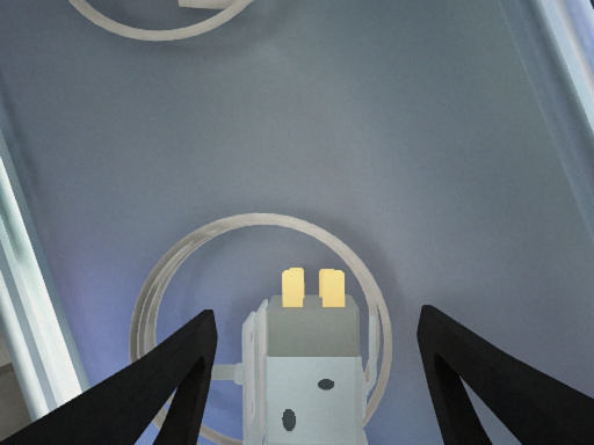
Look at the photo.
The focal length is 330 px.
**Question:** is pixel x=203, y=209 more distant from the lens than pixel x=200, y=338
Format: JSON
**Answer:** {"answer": true}

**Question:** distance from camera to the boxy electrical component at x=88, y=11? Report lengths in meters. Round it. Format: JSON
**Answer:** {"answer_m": 0.11}

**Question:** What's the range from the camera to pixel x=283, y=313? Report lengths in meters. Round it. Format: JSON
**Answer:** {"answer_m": 0.10}

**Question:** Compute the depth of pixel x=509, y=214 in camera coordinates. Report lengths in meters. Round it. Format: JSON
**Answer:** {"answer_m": 0.12}

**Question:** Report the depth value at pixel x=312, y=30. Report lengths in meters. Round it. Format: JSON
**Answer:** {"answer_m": 0.12}

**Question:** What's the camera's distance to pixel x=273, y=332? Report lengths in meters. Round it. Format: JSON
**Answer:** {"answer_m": 0.10}

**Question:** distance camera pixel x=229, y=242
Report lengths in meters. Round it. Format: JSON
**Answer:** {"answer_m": 0.12}

